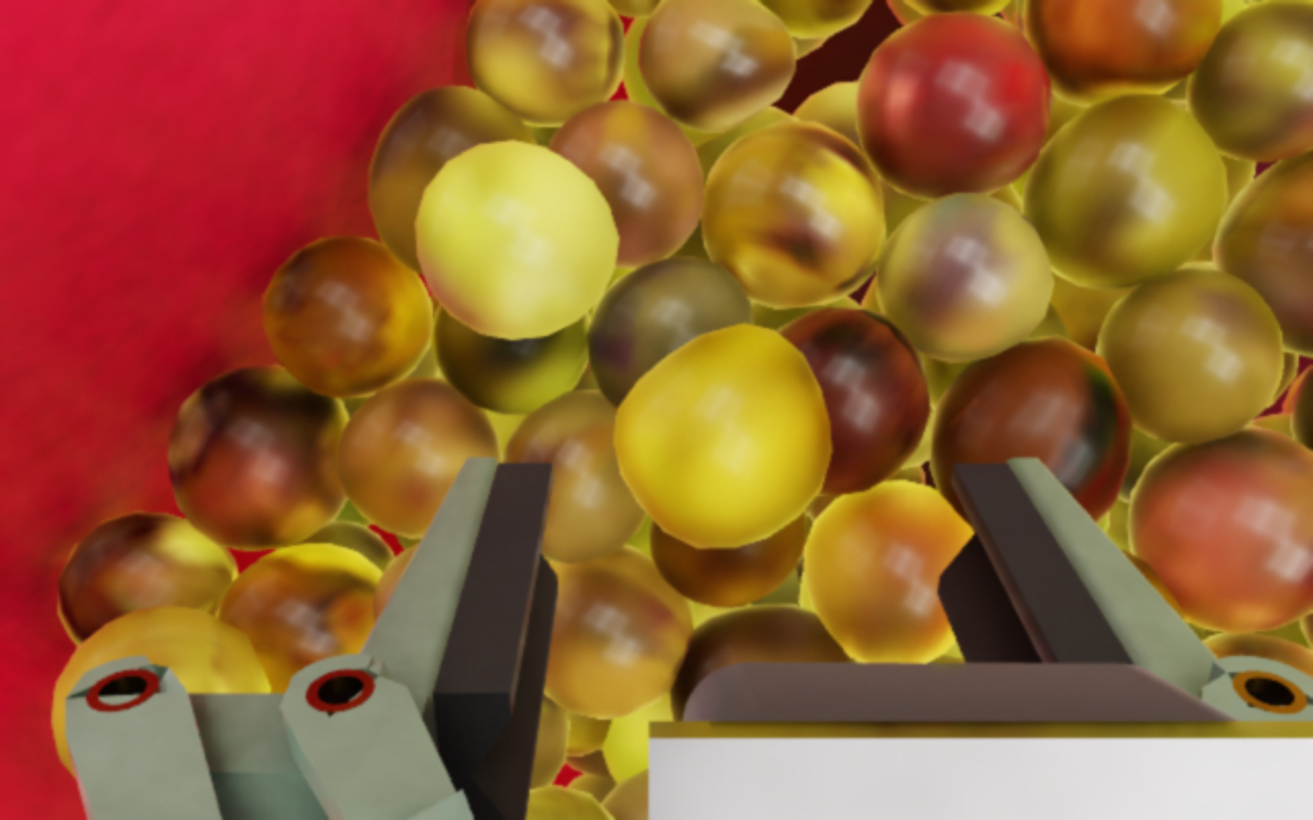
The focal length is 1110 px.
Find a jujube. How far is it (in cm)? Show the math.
Location: (735, 454)
Endpoints: (637, 500), (816, 381)
Apparent size = sqrt((816 - 637)^2 + (500 - 381)^2) = 215 px
True size: about 3.5 cm
Depth = focal length * true size / apparent size = 1110 * 3.5 / 215 = 18.1 cm
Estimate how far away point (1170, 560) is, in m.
0.203
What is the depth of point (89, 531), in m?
0.226
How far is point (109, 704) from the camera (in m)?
0.098
